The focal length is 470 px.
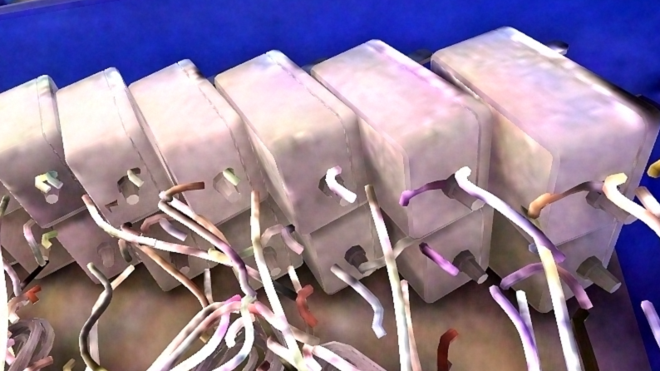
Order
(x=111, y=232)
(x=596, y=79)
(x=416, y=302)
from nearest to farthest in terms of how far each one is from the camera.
(x=596, y=79) → (x=111, y=232) → (x=416, y=302)

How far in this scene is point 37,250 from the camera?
16.1 centimetres

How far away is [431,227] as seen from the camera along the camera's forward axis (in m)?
0.133

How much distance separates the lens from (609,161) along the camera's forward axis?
0.363 feet

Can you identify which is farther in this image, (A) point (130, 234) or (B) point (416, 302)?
(B) point (416, 302)

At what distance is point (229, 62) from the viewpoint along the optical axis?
18.0 cm

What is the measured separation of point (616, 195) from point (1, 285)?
16.9 cm

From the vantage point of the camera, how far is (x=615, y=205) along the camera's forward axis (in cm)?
11.2

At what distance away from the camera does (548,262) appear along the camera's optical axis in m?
0.114

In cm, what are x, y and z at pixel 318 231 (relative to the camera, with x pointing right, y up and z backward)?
(-0.4, -1.4, -14.5)

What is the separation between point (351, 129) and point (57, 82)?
0.152 metres

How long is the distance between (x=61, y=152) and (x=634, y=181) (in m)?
0.164

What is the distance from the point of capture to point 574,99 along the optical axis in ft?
0.373

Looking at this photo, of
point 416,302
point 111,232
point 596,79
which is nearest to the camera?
point 596,79

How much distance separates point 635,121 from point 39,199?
0.173m

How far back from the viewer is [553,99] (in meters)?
0.115

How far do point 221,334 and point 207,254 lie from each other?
0.095 feet

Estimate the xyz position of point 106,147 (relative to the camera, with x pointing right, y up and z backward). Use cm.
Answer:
(-6.9, 1.2, -13.5)

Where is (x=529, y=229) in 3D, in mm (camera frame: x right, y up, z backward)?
(45, -10, -116)

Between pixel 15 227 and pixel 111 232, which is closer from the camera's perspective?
pixel 111 232

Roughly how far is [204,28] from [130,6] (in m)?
0.031

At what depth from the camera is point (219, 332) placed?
0.124 metres

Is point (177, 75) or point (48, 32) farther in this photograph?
point (48, 32)
